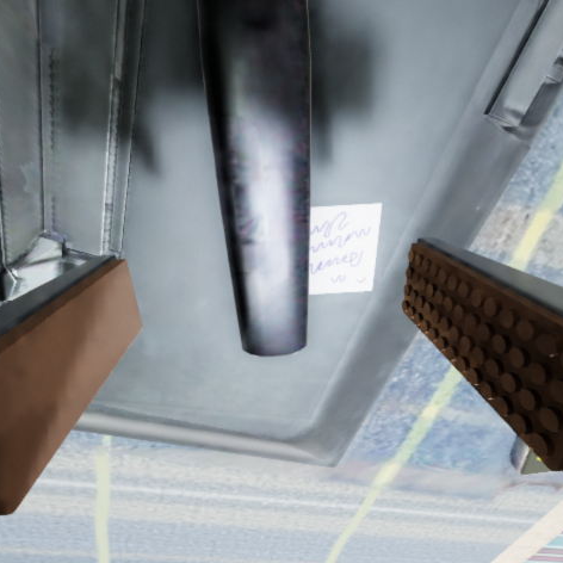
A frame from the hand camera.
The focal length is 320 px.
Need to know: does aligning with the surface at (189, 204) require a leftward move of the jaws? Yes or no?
Yes.
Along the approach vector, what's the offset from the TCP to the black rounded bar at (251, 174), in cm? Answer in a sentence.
Depth-wise, along the approach, the black rounded bar at (251, 174) lies in front of the fingers by 6.3 cm.
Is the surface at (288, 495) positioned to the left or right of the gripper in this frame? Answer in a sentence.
To reach the surface at (288, 495), the hand has to go right.
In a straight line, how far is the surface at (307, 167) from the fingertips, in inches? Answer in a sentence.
The surface at (307, 167) lies roughly 3.0 in from the fingertips.
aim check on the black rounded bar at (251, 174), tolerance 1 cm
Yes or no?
No.
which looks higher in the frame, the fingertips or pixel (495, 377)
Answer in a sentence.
The fingertips are higher in the frame.
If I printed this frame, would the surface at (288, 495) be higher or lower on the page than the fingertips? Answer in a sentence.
In the frame, the surface at (288, 495) appears lower than the fingertips.
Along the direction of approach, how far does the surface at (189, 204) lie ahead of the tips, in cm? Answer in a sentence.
In the pointing direction, the distance still to close between the jaws and the surface at (189, 204) is 8.3 cm.
